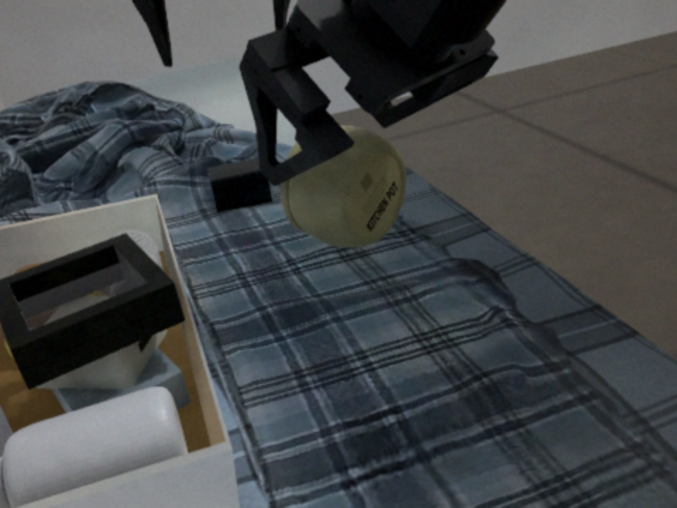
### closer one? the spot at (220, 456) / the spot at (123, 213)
spot at (220, 456)

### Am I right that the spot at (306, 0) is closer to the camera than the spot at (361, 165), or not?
yes

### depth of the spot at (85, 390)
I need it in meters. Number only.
0.298

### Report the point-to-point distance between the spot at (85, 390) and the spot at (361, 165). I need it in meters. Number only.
0.192

